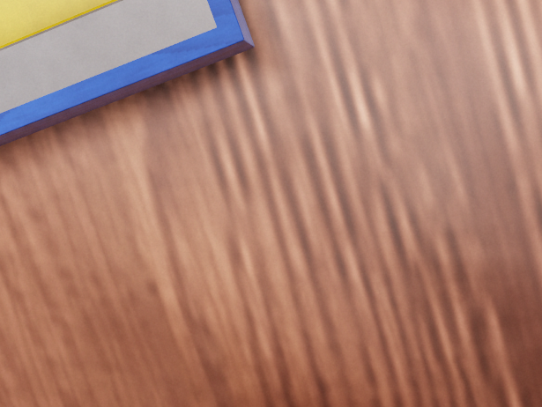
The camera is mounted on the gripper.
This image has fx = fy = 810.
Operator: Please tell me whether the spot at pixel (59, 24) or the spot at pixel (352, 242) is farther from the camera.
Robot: The spot at pixel (352, 242).
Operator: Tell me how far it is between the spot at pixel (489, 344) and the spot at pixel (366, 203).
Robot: 4 cm.
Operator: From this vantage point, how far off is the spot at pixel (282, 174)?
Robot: 18 cm.
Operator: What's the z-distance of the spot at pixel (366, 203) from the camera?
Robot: 18 cm.
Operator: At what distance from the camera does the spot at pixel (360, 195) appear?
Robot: 18 cm.
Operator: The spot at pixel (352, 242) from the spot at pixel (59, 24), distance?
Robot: 8 cm.
